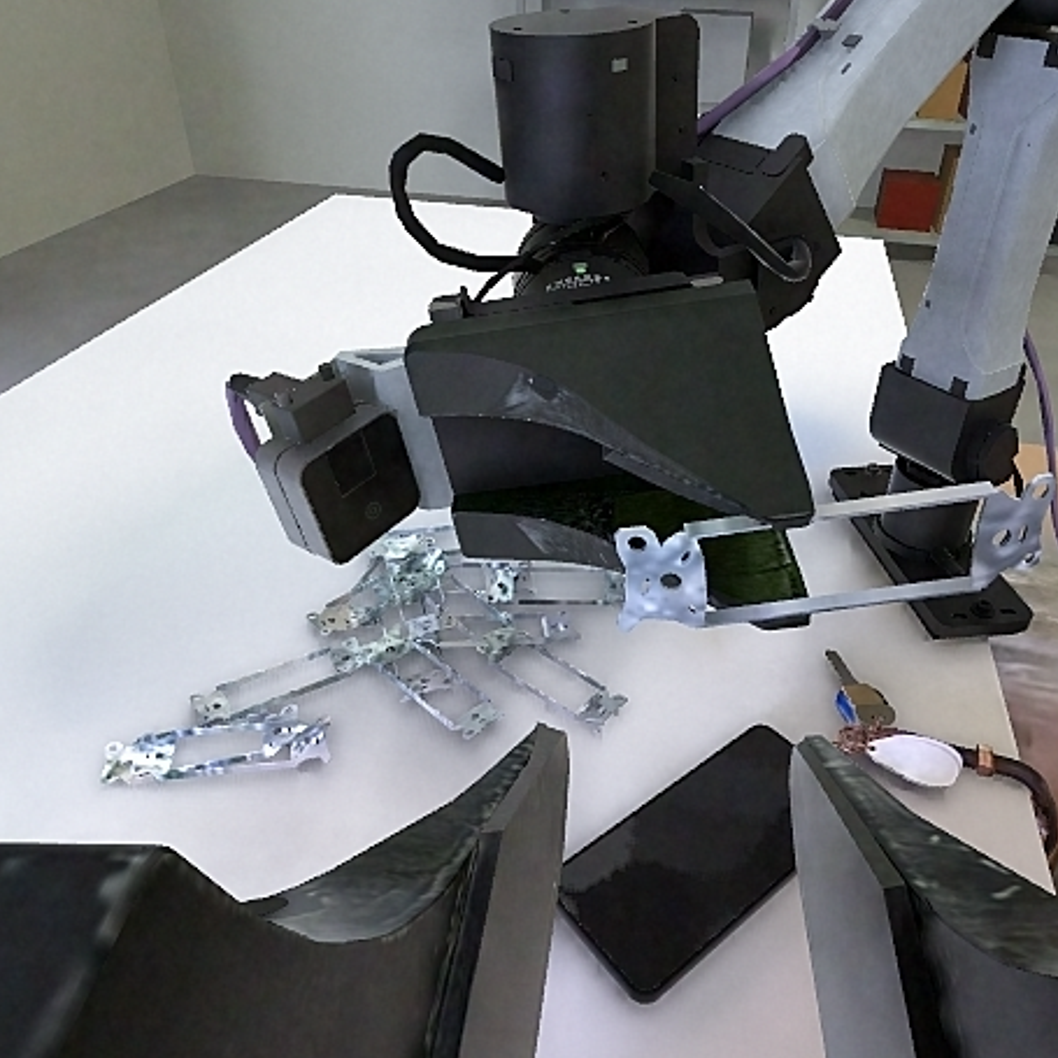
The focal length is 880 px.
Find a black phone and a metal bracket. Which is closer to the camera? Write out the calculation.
Black phone: pixel (612, 894), depth ≈ 42.2 cm
Metal bracket: pixel (673, 603), depth ≈ 21.7 cm
Compare the depths: 21.7 < 42.2
Closer: metal bracket
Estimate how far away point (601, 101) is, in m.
0.290
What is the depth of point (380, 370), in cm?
28.1
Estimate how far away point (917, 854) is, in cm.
8.9
